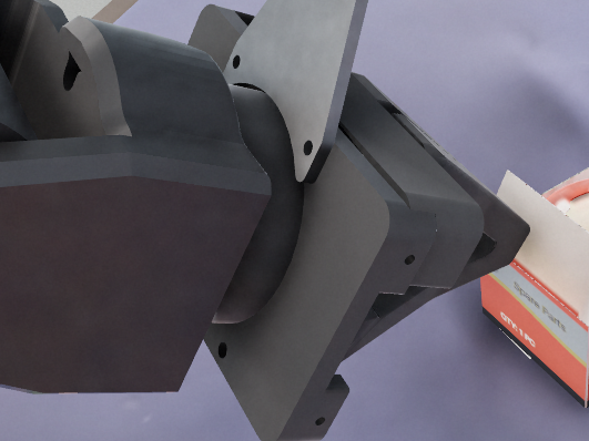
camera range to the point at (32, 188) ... 17 centimeters
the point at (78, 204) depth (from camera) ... 18 centimeters
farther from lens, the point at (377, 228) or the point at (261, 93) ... the point at (261, 93)
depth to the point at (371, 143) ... 23 centimeters
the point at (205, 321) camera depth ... 21 centimeters
